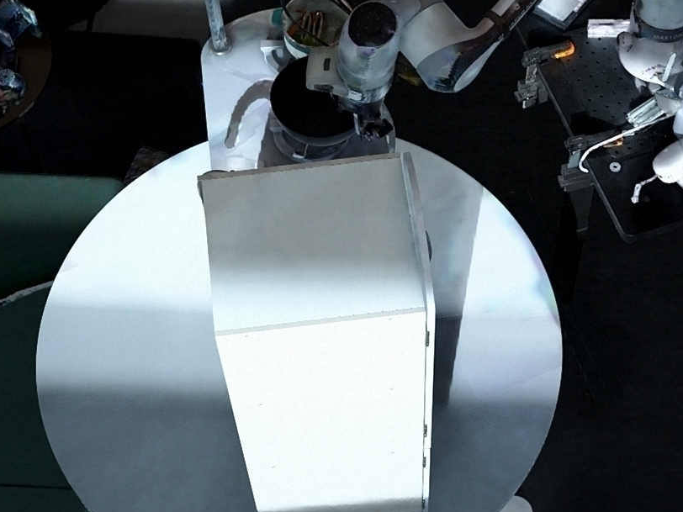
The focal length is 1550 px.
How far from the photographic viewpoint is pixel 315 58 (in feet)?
7.743

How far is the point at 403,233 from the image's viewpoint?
210.5cm

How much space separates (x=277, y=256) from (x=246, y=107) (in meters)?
0.642

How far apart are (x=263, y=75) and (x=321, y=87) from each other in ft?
1.237

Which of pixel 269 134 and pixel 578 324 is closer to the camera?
pixel 269 134

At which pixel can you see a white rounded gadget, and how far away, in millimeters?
[679, 156], 2854 millimeters

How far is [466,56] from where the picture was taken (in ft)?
7.356

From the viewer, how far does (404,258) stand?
6.844ft

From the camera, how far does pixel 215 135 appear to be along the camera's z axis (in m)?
2.651

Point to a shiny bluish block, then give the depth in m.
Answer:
[16,22], 3.825 m

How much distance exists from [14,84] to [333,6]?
1261 mm

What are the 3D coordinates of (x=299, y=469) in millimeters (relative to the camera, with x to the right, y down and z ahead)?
(-68, 340, 2469)

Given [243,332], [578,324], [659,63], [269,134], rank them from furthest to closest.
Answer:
[578,324], [659,63], [269,134], [243,332]

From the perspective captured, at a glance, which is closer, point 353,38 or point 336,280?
point 336,280

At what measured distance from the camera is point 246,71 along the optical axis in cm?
271.4

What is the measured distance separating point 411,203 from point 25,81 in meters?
1.888

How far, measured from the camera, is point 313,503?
2.605 metres

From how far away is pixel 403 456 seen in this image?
2.469 metres

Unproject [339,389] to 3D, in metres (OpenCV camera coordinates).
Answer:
(-0.003, 0.192, 2.224)
